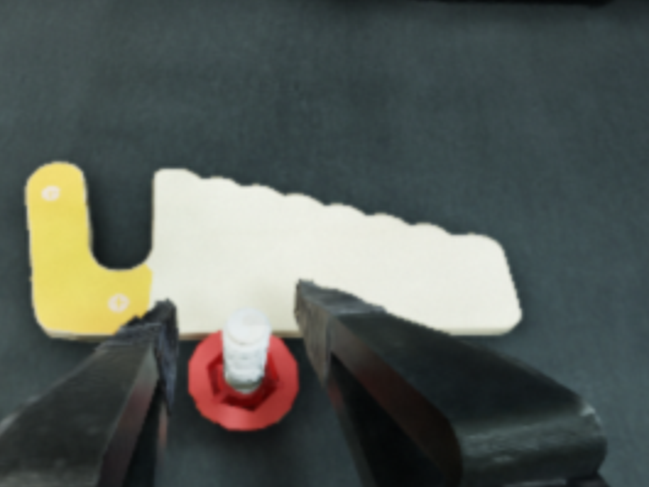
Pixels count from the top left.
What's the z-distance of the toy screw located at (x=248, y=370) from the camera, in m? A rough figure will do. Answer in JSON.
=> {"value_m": 0.14}
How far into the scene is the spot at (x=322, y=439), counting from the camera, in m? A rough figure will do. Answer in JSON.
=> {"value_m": 0.16}
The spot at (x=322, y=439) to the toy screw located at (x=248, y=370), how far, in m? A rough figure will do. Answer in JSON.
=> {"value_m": 0.04}
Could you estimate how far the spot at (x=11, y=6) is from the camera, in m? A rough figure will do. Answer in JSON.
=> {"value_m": 0.26}
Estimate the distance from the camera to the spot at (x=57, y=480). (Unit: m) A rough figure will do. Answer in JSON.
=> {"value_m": 0.06}
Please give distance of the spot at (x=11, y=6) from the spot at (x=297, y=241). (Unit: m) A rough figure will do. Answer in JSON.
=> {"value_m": 0.19}
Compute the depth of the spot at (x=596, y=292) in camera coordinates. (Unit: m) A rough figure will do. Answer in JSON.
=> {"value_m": 0.21}
